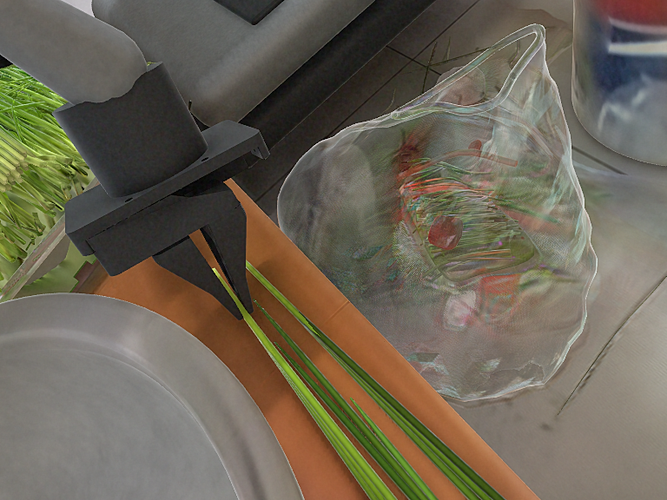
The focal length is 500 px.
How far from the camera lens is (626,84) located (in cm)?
53.3

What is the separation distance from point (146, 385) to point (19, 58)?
0.162 metres

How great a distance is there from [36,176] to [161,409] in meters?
0.213

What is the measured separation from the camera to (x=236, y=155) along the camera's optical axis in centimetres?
24.6

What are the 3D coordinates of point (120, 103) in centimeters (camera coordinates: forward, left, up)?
(22.0, 9.3, 6.4)

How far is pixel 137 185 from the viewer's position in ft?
0.775

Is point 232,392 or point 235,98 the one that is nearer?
point 232,392

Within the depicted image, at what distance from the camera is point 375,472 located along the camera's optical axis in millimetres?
243

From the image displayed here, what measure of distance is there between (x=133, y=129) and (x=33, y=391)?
0.171 meters

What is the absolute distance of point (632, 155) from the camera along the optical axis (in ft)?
2.015

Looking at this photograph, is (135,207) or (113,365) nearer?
(135,207)

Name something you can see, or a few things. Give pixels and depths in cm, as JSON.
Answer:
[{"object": "single green chive stalk", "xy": [371, 478], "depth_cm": 24.2}, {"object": "rectangular tray", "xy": [54, 250], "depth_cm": 37.8}]

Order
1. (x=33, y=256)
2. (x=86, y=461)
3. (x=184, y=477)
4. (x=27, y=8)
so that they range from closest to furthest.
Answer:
(x=27, y=8), (x=184, y=477), (x=86, y=461), (x=33, y=256)

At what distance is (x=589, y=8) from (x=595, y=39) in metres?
0.034

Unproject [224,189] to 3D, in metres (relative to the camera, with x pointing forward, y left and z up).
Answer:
(0.252, 0.055, 0.030)

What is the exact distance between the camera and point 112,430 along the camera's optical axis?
0.303m

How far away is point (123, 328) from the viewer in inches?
8.94

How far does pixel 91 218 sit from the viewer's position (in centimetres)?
23.1
